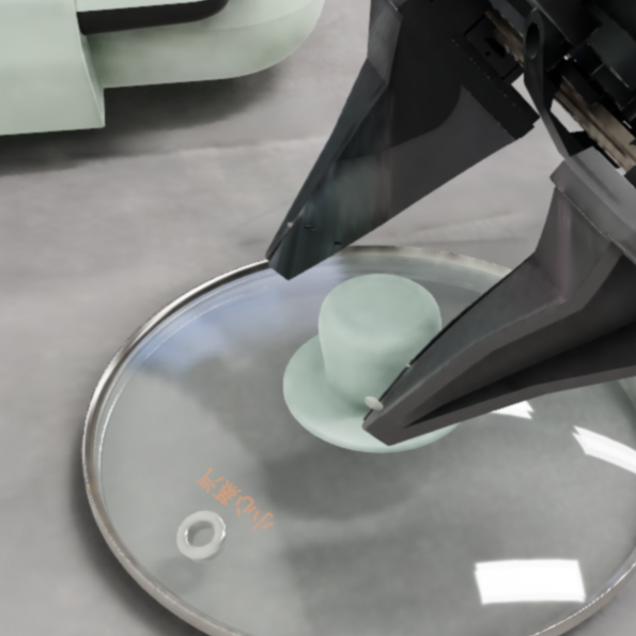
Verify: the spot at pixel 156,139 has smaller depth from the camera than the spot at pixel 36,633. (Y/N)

N.

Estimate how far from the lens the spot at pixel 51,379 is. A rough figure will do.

0.40 meters.

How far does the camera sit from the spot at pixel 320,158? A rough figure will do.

0.36 meters.

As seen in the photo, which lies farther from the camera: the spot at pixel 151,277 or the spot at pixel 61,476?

The spot at pixel 151,277.

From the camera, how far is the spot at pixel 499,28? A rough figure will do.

0.35 meters.

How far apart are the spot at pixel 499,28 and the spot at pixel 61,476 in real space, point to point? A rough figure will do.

0.16 meters.

